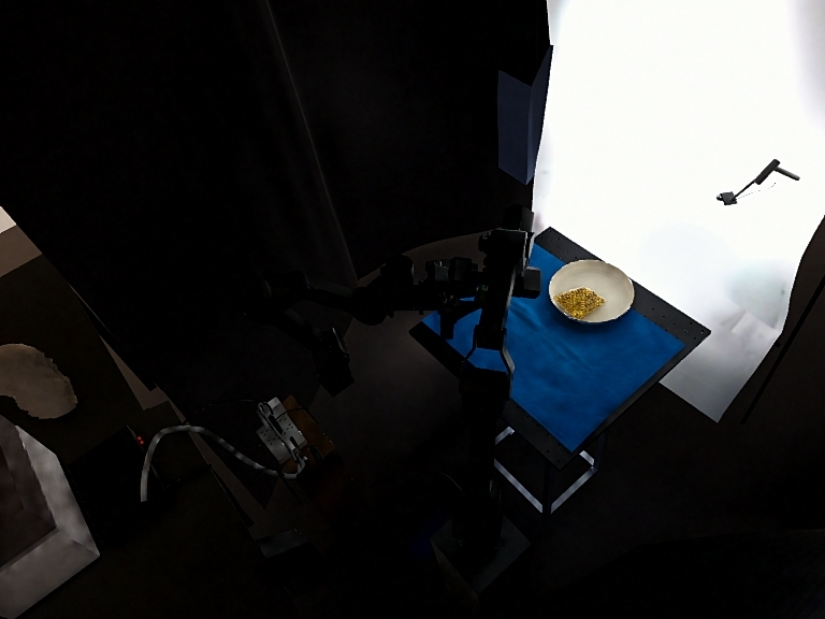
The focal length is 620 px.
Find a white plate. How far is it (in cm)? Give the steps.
Location: (567, 278)
Edges: (549, 292), (633, 292)
Apparent size = 633 - 549 = 84 px
True size ≈ 19.8 cm
Distance from the camera = focal length × true size / apparent size = 620 × 19.8 / 84 = 146.1 cm
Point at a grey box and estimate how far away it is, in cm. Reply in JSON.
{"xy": [75, 553], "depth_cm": 123.2}
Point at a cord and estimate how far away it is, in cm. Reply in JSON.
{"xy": [178, 429], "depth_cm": 141.3}
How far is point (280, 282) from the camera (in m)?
1.222
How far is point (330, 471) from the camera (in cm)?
172.2
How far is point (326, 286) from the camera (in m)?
1.234
